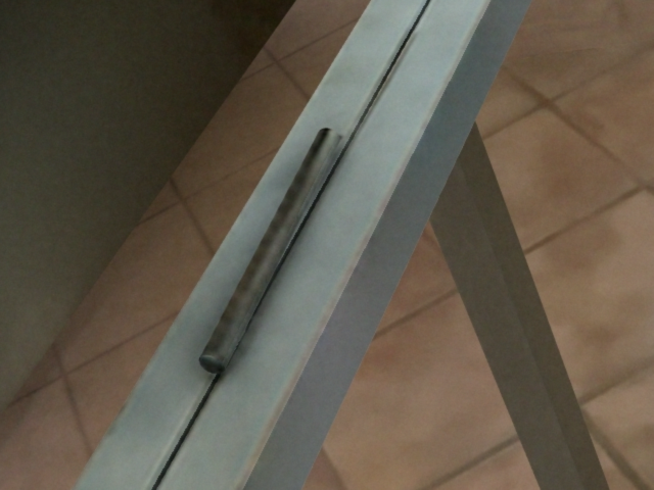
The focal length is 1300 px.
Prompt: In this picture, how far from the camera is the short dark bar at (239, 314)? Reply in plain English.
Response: About 46.4 cm from the camera.

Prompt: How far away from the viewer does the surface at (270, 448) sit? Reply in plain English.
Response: Somewhere near 42.5 cm.

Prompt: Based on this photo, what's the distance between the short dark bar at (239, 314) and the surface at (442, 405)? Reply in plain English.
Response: I'd say 130.9 cm.

